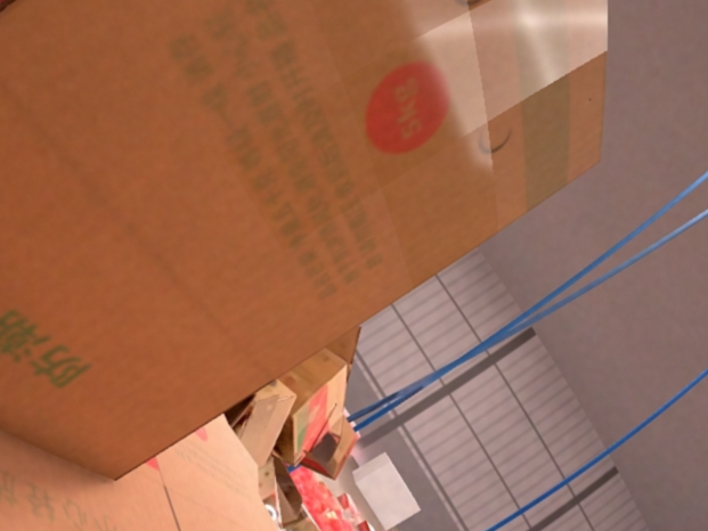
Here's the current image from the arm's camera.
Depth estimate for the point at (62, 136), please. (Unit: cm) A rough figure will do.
About 13 cm.
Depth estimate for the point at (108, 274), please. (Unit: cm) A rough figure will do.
About 16 cm.
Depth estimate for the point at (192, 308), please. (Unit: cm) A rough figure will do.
About 19 cm.
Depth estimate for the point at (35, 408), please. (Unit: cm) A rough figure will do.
About 18 cm.
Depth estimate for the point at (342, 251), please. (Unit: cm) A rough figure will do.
About 21 cm.
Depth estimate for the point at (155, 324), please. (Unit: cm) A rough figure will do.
About 18 cm.
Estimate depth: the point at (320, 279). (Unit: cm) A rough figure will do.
About 22 cm.
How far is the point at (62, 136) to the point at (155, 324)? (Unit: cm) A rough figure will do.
About 8 cm.
